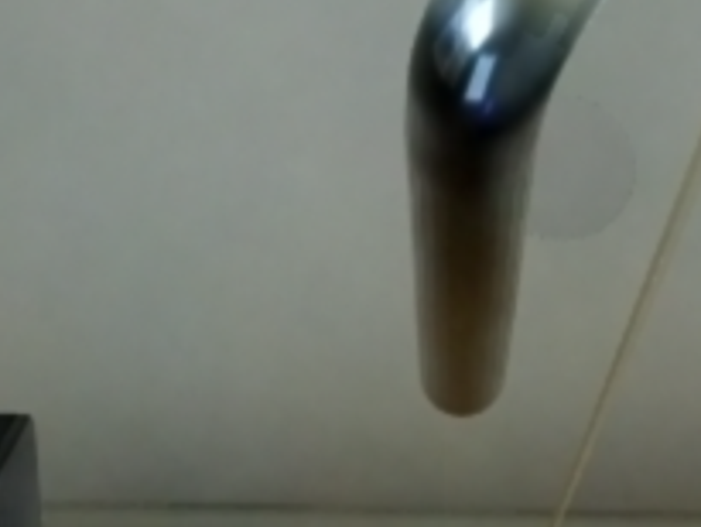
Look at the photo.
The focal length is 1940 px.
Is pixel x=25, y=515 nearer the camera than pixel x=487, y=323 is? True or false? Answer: True.
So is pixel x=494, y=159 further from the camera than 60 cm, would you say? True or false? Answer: False.
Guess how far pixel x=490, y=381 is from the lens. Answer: Maybe 39.1 cm.
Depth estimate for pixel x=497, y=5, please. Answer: Looks like 23.7 cm.
